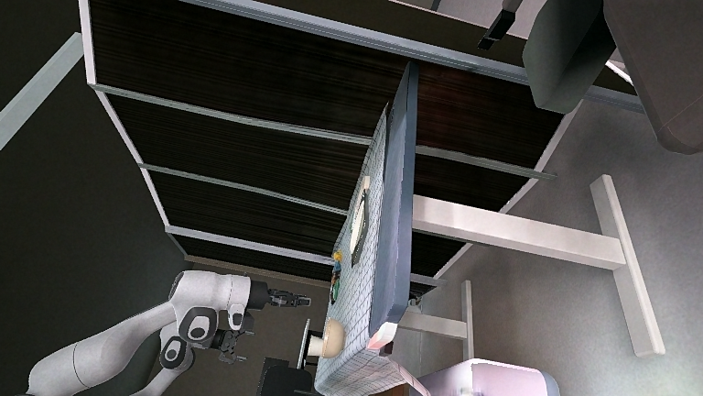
Between point (549,377) and point (399,296), the one closer to the camera is point (399,296).
The distance from the beige bowl seen at (331,351) to point (549,377) is 24.4 in.
distance from point (236,94) to point (140,109) is roughly 16.4 in
Point (319,230) sits 80.0 in from the camera.
In terms of distance to the camera, between point (140,109) and the beige bowl seen at (331,351) the larger belongs to point (140,109).
